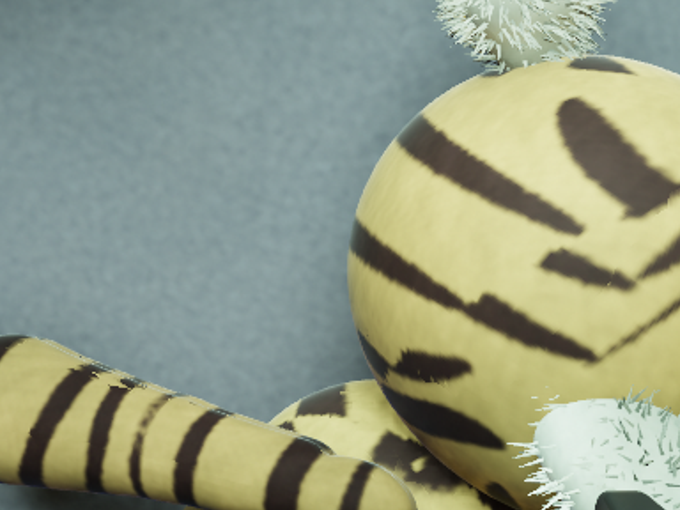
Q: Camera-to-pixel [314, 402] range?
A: 21.2 cm.
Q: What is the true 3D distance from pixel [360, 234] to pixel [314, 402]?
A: 3.8 cm.
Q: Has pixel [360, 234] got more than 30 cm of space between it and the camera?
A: No.
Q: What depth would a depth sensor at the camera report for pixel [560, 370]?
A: 16.5 cm.
